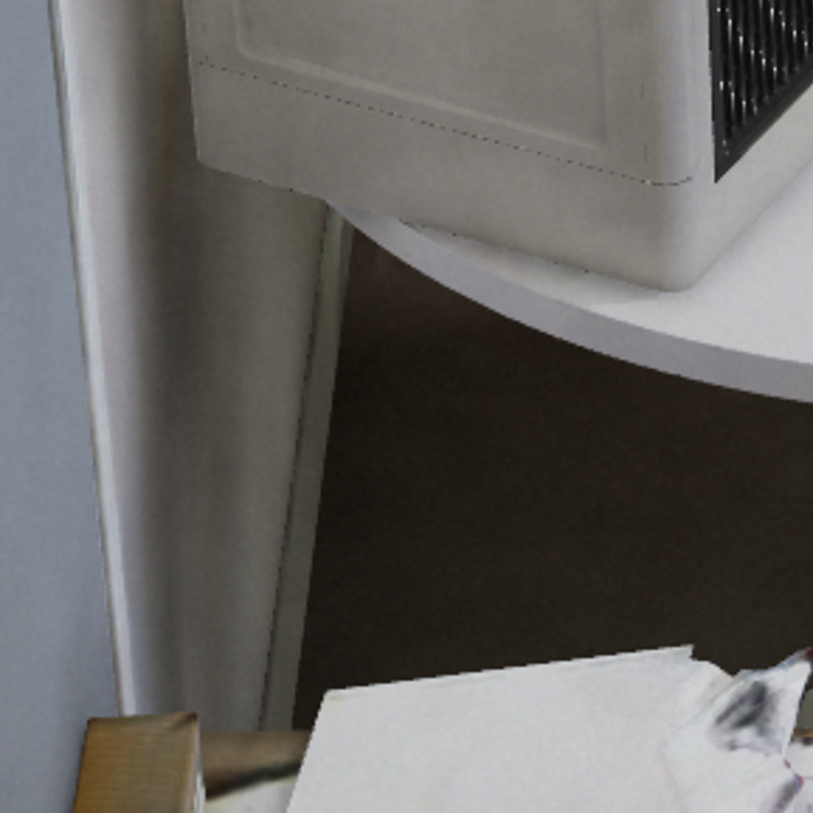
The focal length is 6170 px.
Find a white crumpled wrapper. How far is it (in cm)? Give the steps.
Position in the image: (730, 715)
Endpoints: (669, 730), (792, 730)
Apparent size = 792 - 669 = 123 px
Physical size ≈ 5.4 cm
Distance from the camera = focal length · physical size / apparent size = 6170 · 5.4 / 123 = 270.9 cm
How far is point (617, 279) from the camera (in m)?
3.158
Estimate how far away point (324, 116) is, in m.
3.196
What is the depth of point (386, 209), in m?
3.209
